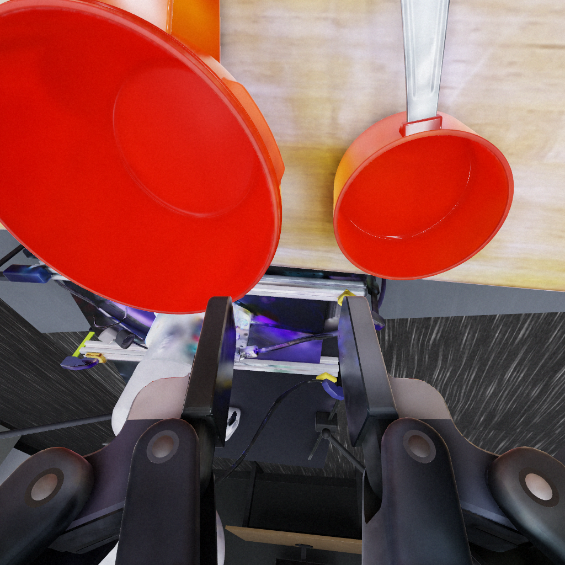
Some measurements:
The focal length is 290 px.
Taking depth into account, point 439,345 and the red measuring cup at 412,173 are 189 cm apart.
Taking depth into account, point 528,279 and point 467,44 are 18 cm apart.
Taking depth into account, point 195,326 and point 175,113 are 34 cm apart.
